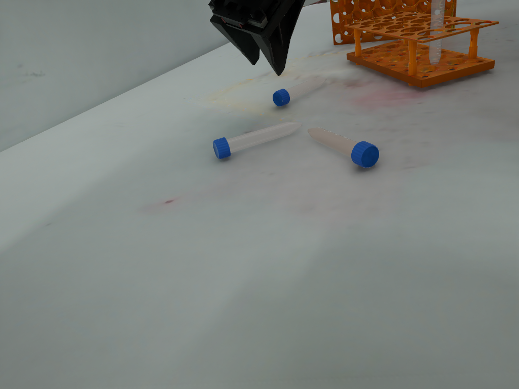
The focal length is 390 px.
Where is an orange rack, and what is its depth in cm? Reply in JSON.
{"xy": [443, 72], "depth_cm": 47.5}
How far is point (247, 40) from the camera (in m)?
0.47
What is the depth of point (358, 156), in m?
0.33
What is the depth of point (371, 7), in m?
0.76
